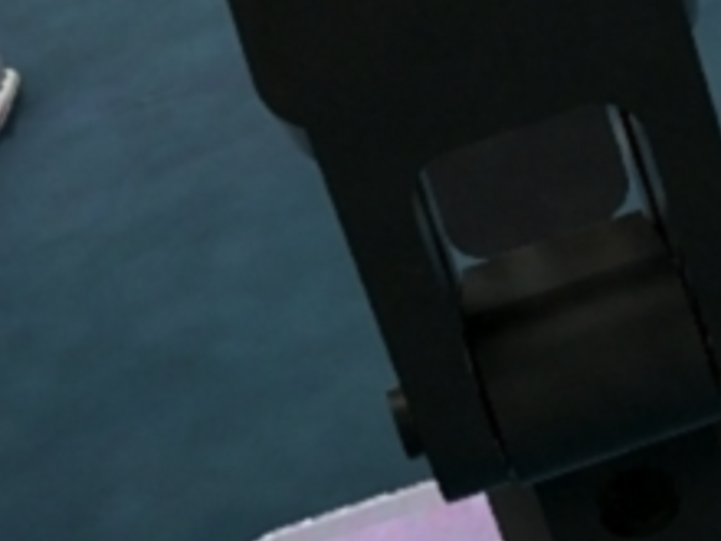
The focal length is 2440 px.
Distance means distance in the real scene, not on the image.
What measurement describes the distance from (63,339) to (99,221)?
0.040 m

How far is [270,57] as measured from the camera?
0.590ft

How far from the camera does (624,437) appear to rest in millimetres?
157

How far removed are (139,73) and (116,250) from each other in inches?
2.93

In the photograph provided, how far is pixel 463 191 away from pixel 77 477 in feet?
0.343

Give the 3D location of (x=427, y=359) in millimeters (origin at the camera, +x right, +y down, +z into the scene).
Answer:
(4, 6, 154)

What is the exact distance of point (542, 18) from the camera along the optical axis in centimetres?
14.6

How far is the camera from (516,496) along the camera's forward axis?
0.188 meters

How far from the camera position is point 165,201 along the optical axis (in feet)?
1.415

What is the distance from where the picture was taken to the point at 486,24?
14.6 cm

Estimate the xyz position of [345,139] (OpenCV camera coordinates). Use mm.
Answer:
(-1, -8, 148)

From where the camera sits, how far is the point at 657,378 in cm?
15.5

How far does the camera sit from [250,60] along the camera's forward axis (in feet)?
0.591

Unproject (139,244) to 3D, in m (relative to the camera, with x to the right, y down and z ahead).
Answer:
(-0.038, -0.004, 0.420)

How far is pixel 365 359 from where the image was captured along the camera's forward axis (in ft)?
1.187
